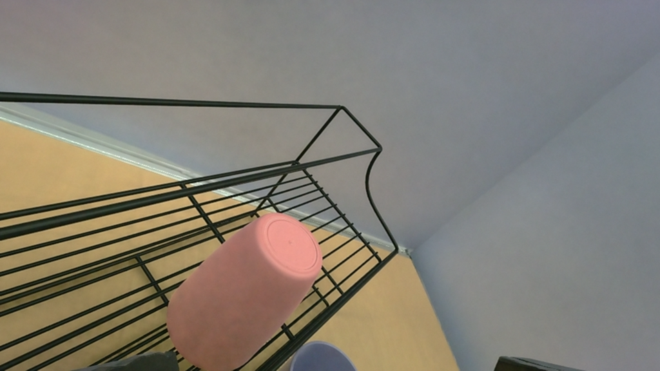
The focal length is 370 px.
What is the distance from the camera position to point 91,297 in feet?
1.268

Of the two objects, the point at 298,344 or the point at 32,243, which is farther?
the point at 32,243

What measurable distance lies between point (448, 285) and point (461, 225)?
138 millimetres

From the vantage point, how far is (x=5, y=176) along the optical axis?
1.360 feet

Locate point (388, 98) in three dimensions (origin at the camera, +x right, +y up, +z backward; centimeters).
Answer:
(9.5, 14.1, -60.4)

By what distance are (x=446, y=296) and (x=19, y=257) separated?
740 mm

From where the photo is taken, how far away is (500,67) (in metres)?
0.605

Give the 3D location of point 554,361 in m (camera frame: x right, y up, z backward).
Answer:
(0.374, -0.292, -0.623)

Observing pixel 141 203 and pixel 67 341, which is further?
pixel 67 341

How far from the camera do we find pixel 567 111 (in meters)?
0.702

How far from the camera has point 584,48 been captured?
611 mm

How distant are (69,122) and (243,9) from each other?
296 millimetres

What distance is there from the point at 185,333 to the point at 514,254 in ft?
2.179

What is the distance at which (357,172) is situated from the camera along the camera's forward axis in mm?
705

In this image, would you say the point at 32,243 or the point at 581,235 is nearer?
the point at 32,243

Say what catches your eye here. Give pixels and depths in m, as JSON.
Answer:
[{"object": "red cup", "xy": [207, 337], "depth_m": 0.246}, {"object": "black dish rack", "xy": [73, 218], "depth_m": 0.166}]

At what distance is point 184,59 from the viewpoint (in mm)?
498

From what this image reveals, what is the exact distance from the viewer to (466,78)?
607 millimetres
